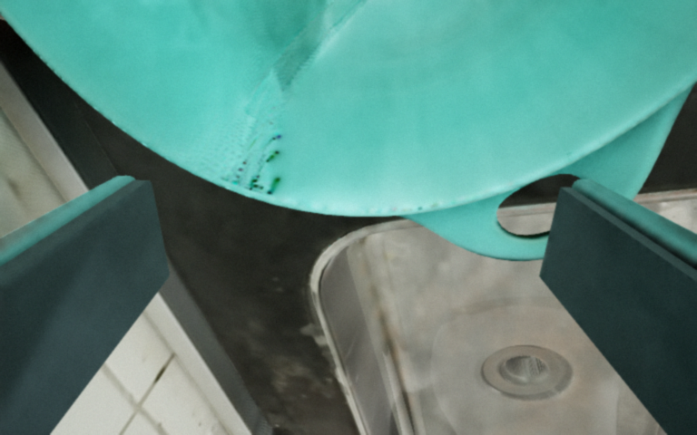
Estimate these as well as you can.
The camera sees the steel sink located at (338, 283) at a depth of 35.0 cm.
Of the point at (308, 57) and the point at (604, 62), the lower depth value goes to the point at (604, 62).
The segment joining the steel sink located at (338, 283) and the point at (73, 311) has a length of 30.0 cm.
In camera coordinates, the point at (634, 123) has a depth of 10.1 cm.
